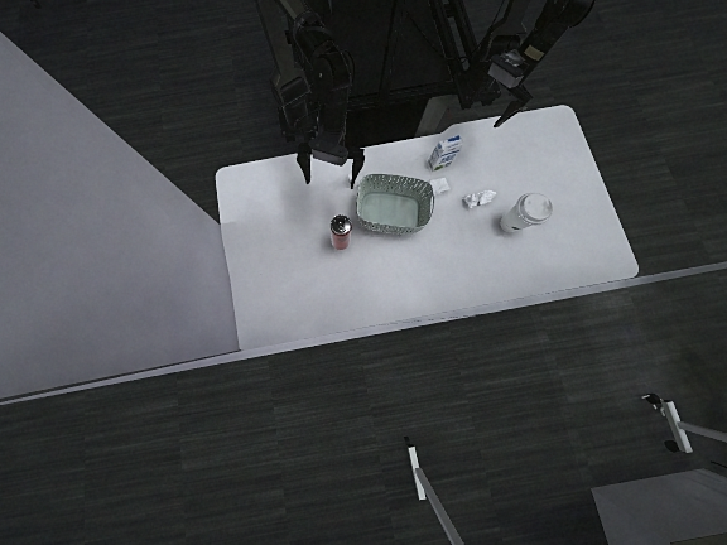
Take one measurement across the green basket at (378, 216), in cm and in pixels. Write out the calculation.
Real size: about 17.2 cm
Edge pixels: (392, 233), (397, 175)
Size in pixels = sqrt((397 - 392)^2 + (233 - 175)^2) = 58 px
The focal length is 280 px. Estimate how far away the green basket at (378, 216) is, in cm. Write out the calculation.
Distance from the camera = focal length * real size / size in pixels = 280 * 17.2 / 58 = 83.0 cm
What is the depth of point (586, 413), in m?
1.440
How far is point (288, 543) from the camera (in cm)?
136.7
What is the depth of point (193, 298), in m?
0.624
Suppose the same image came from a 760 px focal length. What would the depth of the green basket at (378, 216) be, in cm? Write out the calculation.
Distance from the camera = focal length * real size / size in pixels = 760 * 17.2 / 58 = 225.4 cm
